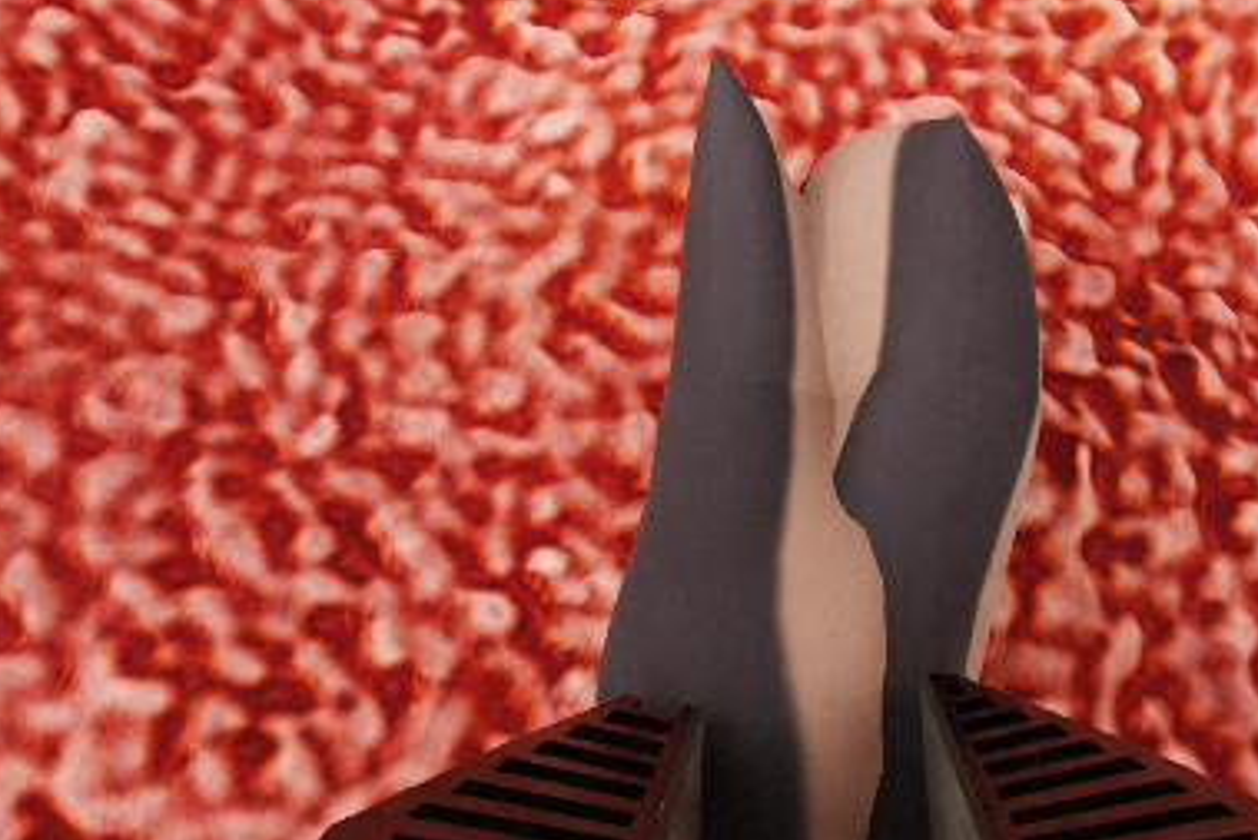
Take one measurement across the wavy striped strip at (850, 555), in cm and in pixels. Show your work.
True size ≈ 4.5 cm
Edges: (640, 519), (1002, 582)
Size in the image = √((1002 − 640)² + (582 − 519)²) = 367 px
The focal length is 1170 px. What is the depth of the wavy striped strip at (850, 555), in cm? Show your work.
Distance from the camera = focal length × true size / size in the image = 1170 × 4.5 / 367 = 14.3 cm
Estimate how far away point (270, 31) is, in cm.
25.9
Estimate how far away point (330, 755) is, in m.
0.189
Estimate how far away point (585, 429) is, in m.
0.218
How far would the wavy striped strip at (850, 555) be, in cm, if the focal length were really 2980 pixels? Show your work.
Distance from the camera = focal length × true size / size in the image = 2980 × 4.5 / 367 = 36.5 cm
